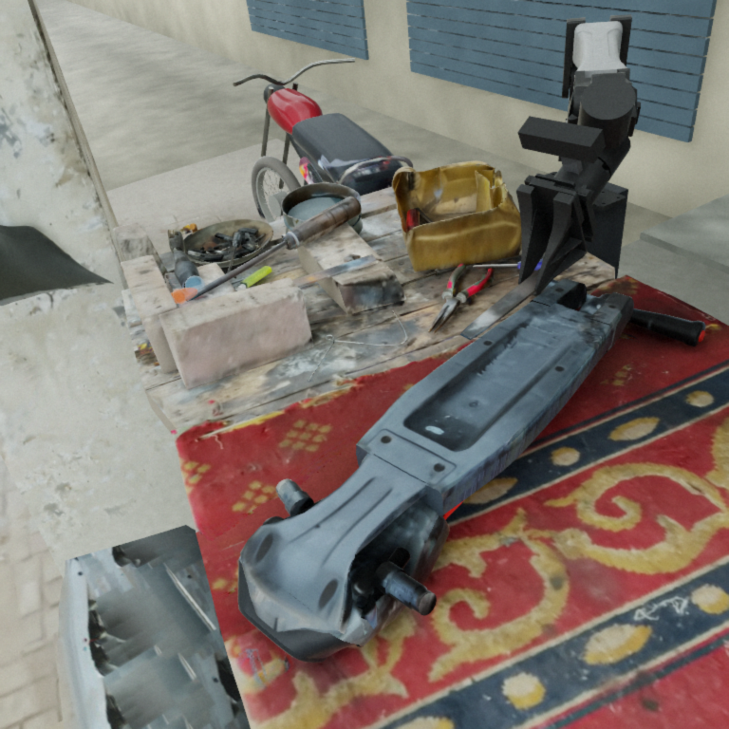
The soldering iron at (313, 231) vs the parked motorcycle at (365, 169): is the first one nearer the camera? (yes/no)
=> yes
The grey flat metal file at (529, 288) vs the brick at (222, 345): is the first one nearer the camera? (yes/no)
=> yes
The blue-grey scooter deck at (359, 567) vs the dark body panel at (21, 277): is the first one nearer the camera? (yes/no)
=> yes
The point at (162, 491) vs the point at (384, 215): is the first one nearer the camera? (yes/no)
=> no
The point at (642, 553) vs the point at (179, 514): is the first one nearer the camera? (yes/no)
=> yes
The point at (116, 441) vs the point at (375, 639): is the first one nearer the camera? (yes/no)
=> no
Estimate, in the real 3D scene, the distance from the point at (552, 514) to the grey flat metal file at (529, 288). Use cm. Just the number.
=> 27.0
